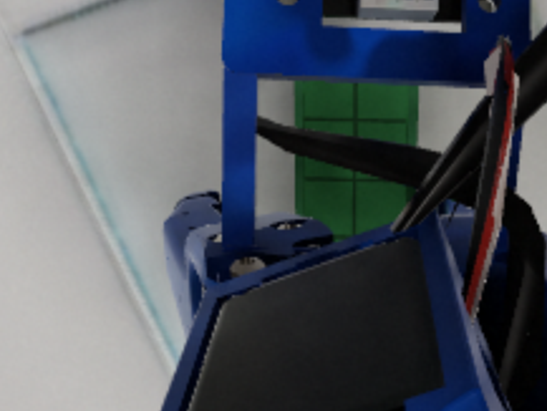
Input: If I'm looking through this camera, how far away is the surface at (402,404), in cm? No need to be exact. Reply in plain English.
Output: 7 centimetres, roughly.
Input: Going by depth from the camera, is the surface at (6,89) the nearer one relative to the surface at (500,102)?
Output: No.
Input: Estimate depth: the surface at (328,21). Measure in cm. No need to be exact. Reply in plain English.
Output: About 23 centimetres.
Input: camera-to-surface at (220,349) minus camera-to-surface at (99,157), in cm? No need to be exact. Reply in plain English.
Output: Just about -16 centimetres.
